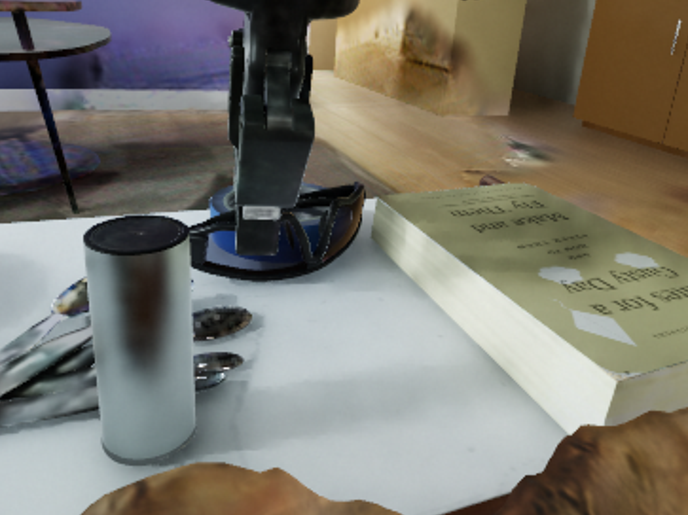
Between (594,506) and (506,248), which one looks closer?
(594,506)

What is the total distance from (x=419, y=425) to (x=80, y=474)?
12.2 centimetres

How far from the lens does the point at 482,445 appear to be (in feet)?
0.735

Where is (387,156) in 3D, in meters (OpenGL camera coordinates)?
(0.175, 0.407, -2.203)

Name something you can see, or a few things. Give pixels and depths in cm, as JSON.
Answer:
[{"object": "cylindrical container", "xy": [154, 319], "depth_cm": 18.4}, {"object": "book", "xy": [577, 328], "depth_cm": 23.6}]

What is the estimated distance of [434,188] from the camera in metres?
1.865

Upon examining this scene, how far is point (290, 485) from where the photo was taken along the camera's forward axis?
5.45 inches

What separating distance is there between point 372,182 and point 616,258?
5.016 ft

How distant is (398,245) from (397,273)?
0.018 m

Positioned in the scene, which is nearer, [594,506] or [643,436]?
[594,506]

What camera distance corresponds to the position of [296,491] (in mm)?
137

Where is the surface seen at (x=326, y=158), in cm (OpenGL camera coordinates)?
(-5.8, 36.8, -203.8)

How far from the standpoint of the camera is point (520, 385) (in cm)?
25.5

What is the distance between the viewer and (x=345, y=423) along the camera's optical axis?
0.232m

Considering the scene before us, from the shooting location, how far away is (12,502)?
0.631 feet

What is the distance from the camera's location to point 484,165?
2.165m

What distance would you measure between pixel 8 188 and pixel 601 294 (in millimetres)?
1655

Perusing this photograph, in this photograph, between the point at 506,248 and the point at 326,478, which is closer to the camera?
the point at 326,478
